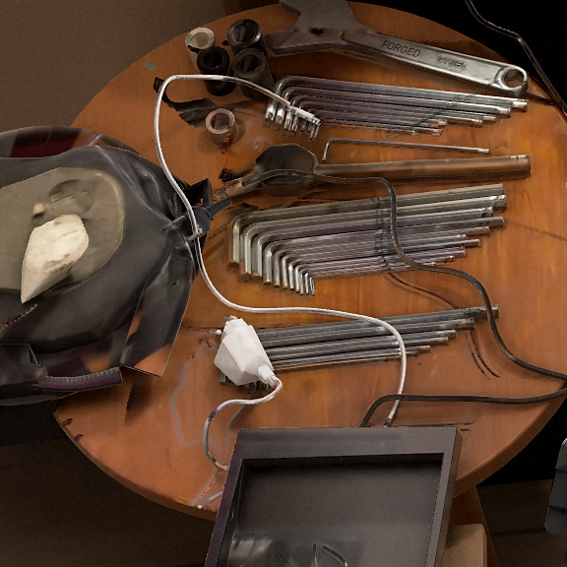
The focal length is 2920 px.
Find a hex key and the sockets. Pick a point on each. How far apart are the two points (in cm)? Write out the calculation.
Hex key: pixel (309, 91), depth ≈ 251.2 cm
Sockets: pixel (249, 63), depth ≈ 251.9 cm
Offset in the image plane ≈ 5.7 cm
Depth offset = 251.9 − 251.2 = 0.7 cm
Distance = √(offset in the image plane² + depth offset²) = √(5.7² + 0.7²) = 5.7 cm
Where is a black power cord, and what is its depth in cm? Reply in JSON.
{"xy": [409, 398], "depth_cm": 233.9}
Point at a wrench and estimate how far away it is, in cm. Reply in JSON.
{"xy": [337, 23], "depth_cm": 253.8}
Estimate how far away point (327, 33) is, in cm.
253.4
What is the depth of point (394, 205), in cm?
242.0
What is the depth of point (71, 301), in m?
2.37
